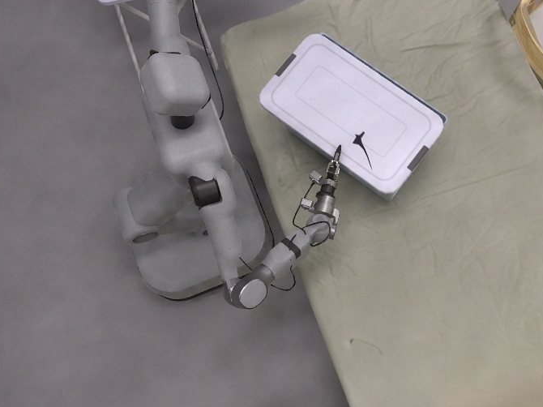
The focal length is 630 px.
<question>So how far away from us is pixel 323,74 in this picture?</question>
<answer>Approx. 2.27 m.</answer>
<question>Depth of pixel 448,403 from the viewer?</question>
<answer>Approx. 2.27 m.</answer>
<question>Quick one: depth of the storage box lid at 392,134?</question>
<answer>Approx. 2.18 m.</answer>
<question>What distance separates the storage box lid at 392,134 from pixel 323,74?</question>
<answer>Approx. 0.34 m.</answer>
